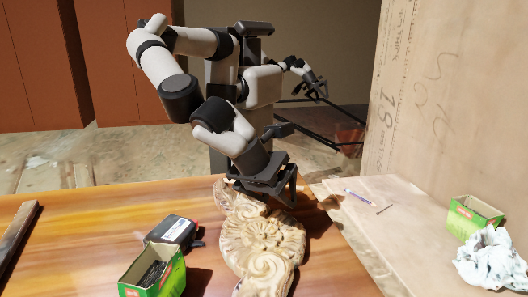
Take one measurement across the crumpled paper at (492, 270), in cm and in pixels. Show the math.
Real span ≈ 8.9 cm
Edges: (470, 284), (518, 255)
Span in pixels = √((518 - 470)² + (284 - 255)²) = 56 px
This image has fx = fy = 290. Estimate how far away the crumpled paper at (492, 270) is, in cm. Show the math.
Depth = focal length × real span / span in pixels = 290 × 8.9 / 56 = 46.1 cm
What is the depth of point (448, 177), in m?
0.668
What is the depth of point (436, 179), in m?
0.705
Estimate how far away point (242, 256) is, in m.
0.472
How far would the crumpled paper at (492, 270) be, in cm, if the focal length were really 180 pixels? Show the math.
Depth = focal length × real span / span in pixels = 180 × 8.9 / 56 = 28.6 cm
